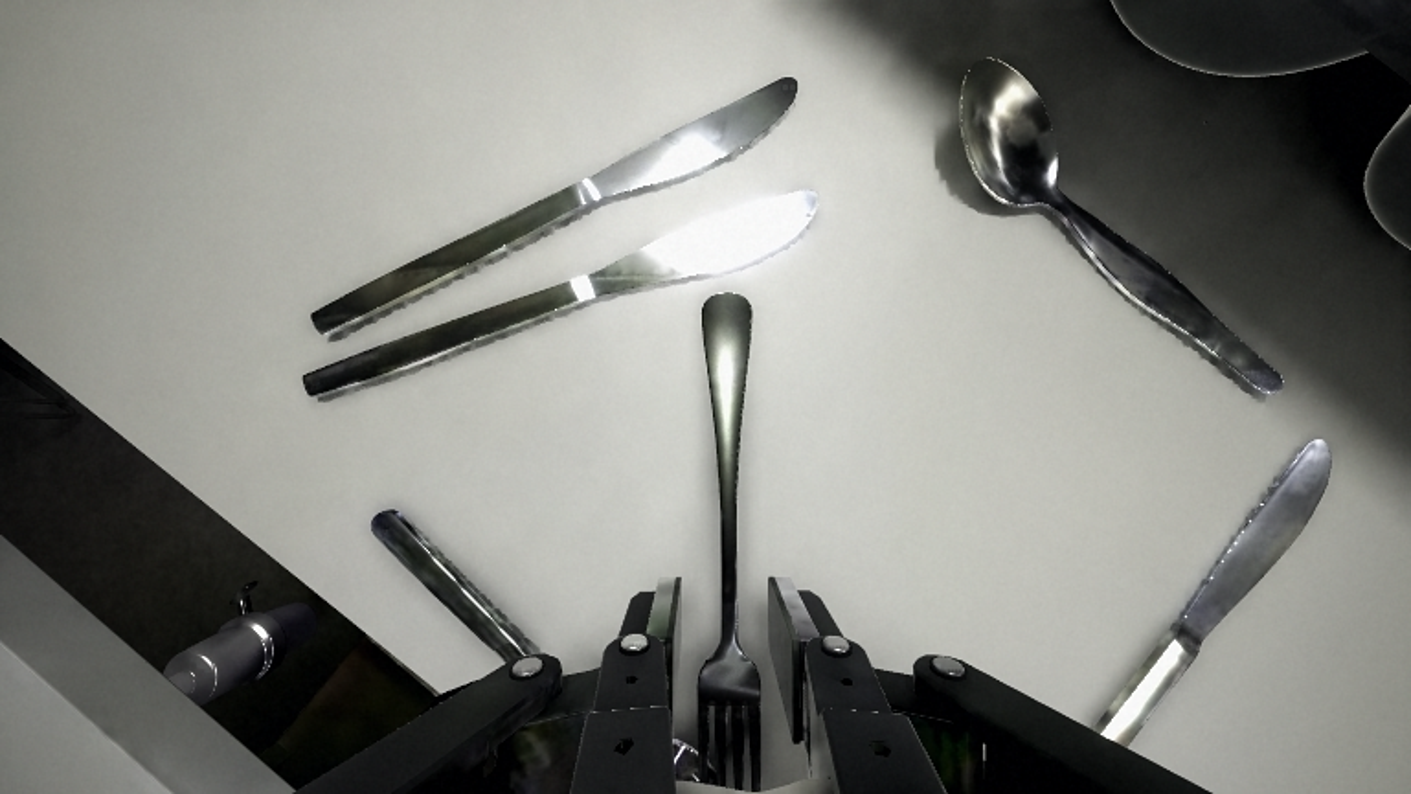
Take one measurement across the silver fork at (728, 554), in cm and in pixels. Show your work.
Actual size: about 16.1 cm
Edges: (728, 292), (728, 705)
Size in the image = 705 - 292 = 413 px
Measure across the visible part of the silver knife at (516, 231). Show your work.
Actual size: about 21.2 cm
Edges: (316, 329), (795, 96)
Size in the image = sqrt((795 - 316)^2 + (329 - 96)^2) = 533 px
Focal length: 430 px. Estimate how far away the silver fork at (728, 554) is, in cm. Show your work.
Distance = focal length * actual size / size in the image = 430 * 16.1 / 413 = 16.8 cm
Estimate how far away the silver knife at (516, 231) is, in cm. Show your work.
Distance = focal length * actual size / size in the image = 430 * 21.2 / 533 = 17.1 cm
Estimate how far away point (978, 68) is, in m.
0.155
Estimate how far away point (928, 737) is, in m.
0.074
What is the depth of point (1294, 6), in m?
0.137
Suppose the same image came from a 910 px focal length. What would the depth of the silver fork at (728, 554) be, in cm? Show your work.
Distance = focal length * actual size / size in the image = 910 * 16.1 / 413 = 35.5 cm
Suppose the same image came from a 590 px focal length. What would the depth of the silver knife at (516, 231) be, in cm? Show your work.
Distance = focal length * actual size / size in the image = 590 * 21.2 / 533 = 23.5 cm
